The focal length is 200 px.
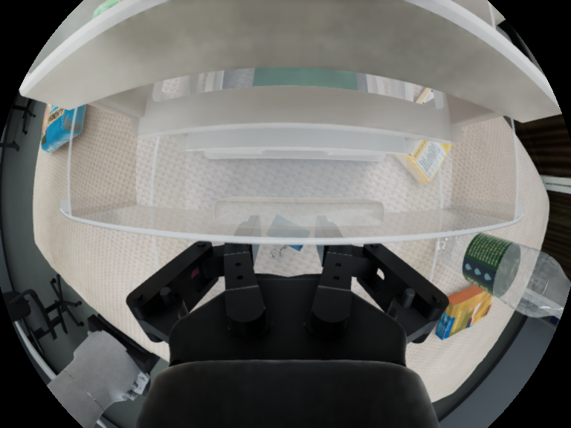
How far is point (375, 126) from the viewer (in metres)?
0.091

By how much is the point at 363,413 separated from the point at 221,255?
100 millimetres

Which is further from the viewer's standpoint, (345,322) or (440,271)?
(440,271)

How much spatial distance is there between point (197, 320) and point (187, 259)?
0.131 ft

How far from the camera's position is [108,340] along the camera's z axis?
239 millimetres

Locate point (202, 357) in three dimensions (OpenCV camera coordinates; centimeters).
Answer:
(-2.4, 4.2, 4.6)

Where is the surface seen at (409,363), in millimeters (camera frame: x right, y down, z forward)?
(240, 290, 265)

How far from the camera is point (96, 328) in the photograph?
249 millimetres

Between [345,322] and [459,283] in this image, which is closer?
[345,322]

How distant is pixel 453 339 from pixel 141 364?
0.645 meters

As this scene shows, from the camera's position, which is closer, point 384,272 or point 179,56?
point 179,56

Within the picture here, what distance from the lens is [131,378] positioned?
0.225 meters

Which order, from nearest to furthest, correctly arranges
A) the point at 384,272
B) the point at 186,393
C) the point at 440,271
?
the point at 186,393, the point at 384,272, the point at 440,271

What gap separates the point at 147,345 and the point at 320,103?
45.8 cm

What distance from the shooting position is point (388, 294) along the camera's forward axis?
0.278 feet

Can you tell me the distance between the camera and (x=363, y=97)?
8.8 cm

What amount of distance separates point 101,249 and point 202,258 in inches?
12.36

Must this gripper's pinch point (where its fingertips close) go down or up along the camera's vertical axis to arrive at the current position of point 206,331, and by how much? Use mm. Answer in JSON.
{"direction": "down", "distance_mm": 26}

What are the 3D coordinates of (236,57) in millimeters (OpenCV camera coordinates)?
(-11, -36, 36)

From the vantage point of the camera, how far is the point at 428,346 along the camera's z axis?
261mm

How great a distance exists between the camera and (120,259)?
245mm

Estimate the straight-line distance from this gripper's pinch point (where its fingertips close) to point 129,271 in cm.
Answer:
28.0

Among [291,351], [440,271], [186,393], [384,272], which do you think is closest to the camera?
[186,393]

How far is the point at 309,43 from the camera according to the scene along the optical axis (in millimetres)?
32

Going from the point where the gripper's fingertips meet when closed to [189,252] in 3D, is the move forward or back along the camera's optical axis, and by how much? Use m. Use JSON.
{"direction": "back", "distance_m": 0.054}

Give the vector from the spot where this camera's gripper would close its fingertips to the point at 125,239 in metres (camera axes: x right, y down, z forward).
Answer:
(-0.246, 0.027, 0.089)
